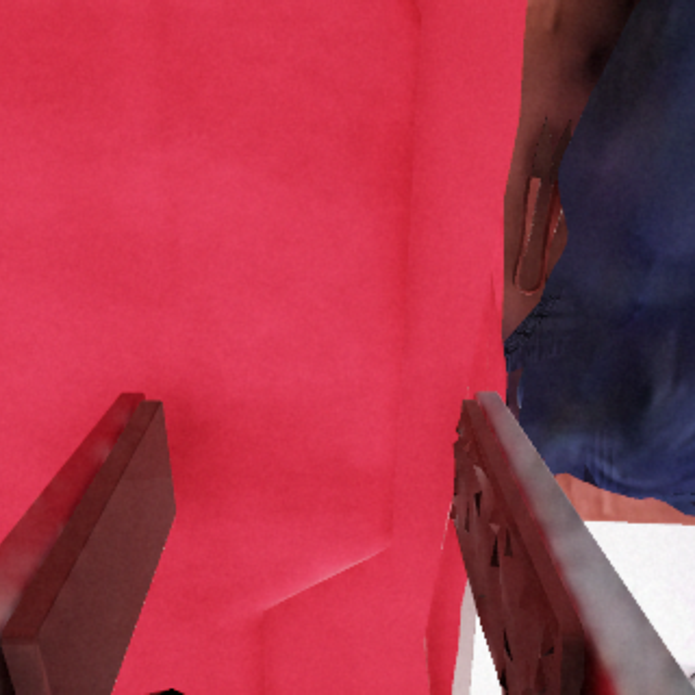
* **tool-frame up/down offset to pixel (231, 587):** down 37 mm
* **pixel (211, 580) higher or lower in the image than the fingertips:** lower
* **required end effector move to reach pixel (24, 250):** left 48 mm; up 28 mm; forward 18 mm
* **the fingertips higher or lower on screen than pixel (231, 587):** higher
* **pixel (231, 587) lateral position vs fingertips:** left 16 mm
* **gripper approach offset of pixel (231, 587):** 10 mm
